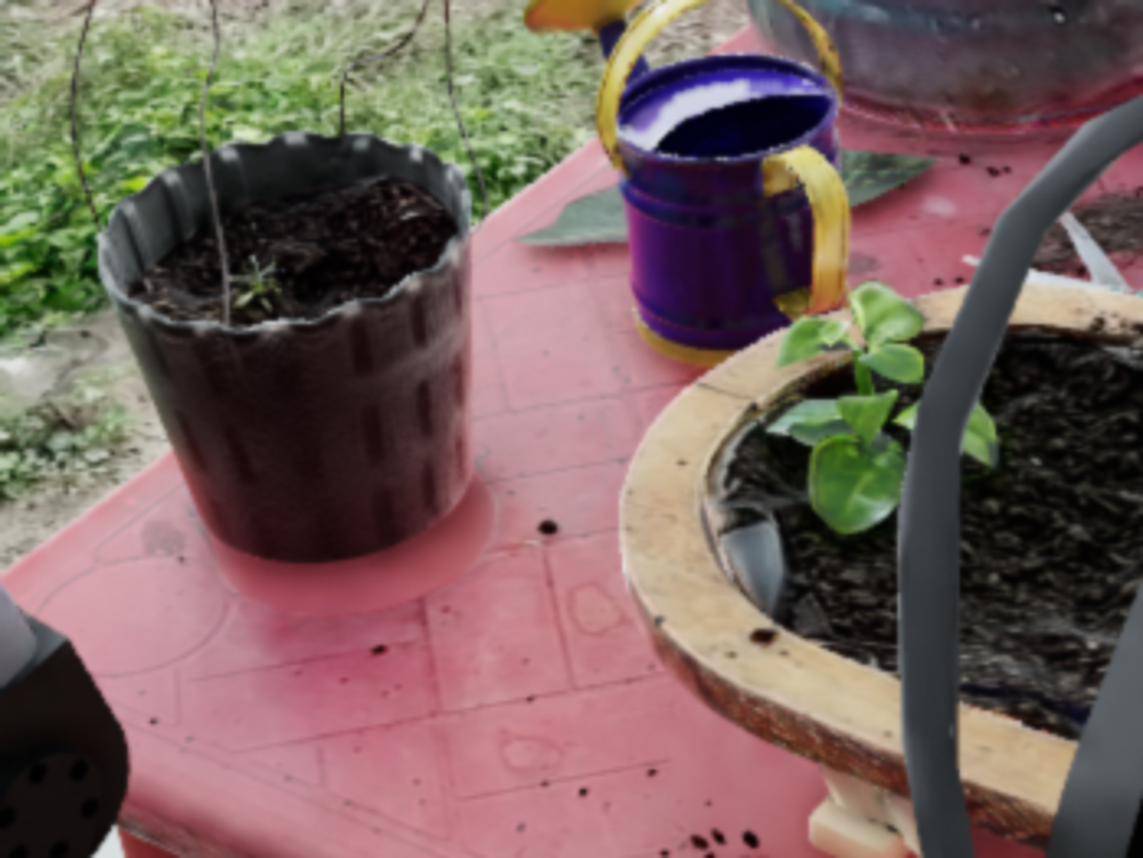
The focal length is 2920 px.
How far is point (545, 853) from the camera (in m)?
0.928
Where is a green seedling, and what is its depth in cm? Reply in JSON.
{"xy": [843, 486], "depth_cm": 90.0}
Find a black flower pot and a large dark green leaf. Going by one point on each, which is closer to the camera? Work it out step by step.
Black flower pot: at (280, 279), depth ~ 106.2 cm
Large dark green leaf: at (597, 211), depth ~ 125.3 cm
Compare the depths: 106.2 < 125.3
Closer to the camera: black flower pot
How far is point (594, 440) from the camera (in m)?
1.117
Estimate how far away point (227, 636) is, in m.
1.031
